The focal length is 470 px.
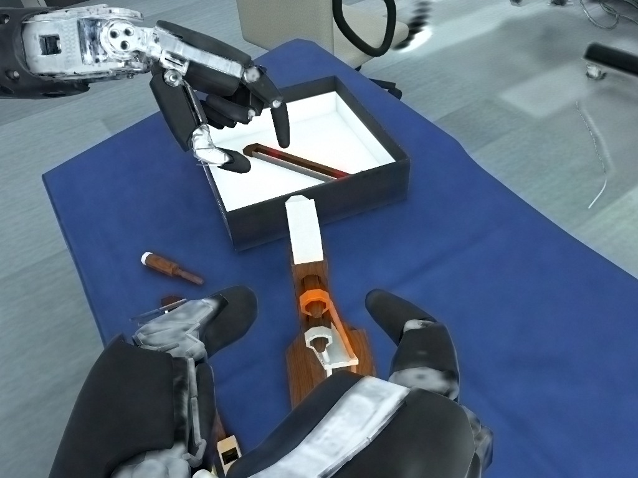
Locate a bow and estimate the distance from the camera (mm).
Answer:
[298, 161], 729 mm

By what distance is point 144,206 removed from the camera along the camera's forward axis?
27.41 inches

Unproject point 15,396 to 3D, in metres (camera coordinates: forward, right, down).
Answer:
(1.271, -0.822, 0.426)

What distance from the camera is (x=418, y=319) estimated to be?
163 mm

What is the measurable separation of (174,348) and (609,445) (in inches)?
17.92

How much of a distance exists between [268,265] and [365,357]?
0.230 m

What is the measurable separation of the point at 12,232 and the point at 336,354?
5.926 feet

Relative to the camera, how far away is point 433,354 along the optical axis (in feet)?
0.453

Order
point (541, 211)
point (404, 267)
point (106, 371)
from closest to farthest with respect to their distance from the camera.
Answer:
point (106, 371) → point (404, 267) → point (541, 211)

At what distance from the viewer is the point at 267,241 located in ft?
2.068

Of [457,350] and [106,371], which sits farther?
[457,350]

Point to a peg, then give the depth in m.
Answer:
(149, 261), 0.603 m

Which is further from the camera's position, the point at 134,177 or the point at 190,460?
the point at 134,177

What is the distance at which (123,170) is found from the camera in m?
0.760

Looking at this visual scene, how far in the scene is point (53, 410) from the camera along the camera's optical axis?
1.238 metres

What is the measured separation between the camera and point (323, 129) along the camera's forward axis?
0.802 meters

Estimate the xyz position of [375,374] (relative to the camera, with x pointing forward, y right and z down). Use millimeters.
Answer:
(404, 49, 117)

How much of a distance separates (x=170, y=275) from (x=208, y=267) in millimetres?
48

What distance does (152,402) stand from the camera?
115mm
